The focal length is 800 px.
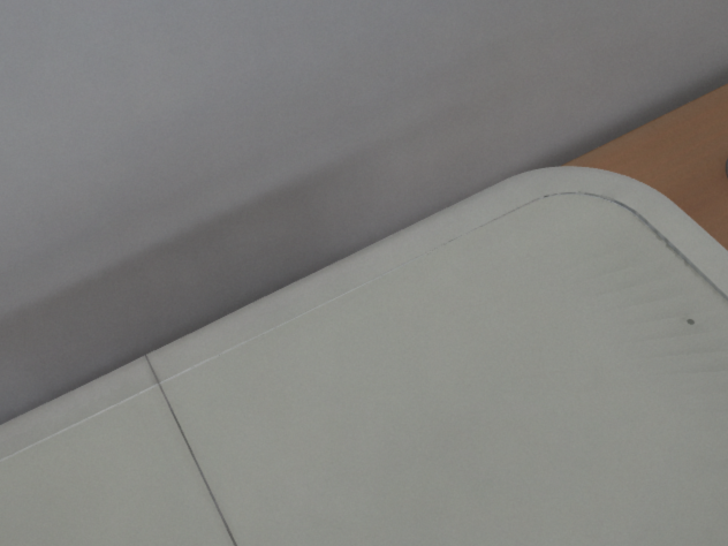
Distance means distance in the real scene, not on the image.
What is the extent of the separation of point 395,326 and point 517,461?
0.084 metres

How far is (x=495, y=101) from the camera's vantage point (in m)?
0.672

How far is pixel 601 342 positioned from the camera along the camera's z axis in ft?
1.287

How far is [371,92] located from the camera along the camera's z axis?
0.583 metres

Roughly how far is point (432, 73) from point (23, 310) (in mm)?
342

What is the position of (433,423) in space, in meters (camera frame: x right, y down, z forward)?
(0.030, 0.067, 0.369)

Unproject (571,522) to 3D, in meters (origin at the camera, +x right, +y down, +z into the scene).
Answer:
(0.082, 0.101, 0.344)

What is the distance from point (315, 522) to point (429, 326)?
0.110 m

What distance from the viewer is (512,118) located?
70.1cm

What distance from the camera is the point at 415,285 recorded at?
41.2cm

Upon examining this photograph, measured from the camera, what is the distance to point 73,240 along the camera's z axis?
523mm

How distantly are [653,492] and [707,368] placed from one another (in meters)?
0.066

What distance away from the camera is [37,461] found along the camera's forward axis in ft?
1.171

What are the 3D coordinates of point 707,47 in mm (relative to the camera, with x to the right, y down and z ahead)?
(297, -199, 785)

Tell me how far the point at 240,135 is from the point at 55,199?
0.131 m

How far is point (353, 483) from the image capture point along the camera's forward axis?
1.156 feet

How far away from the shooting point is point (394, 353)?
0.390m
